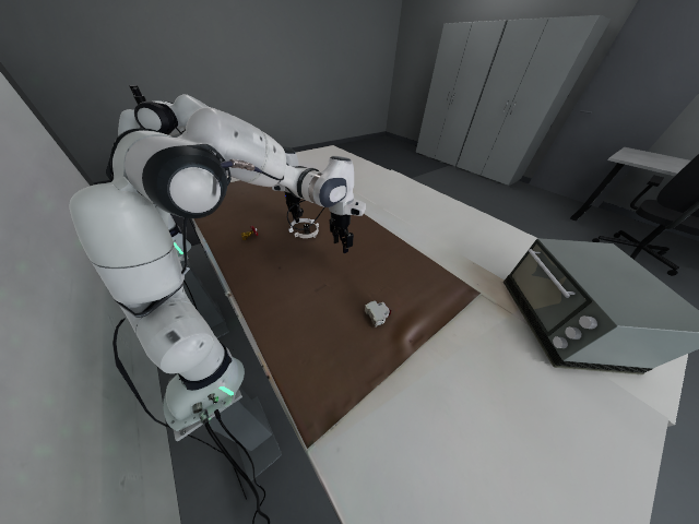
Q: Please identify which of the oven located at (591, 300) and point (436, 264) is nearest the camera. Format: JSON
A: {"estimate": "oven located at (591, 300)"}
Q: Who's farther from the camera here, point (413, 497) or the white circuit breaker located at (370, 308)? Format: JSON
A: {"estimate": "white circuit breaker located at (370, 308)"}
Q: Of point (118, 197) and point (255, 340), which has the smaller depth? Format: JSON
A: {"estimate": "point (118, 197)"}
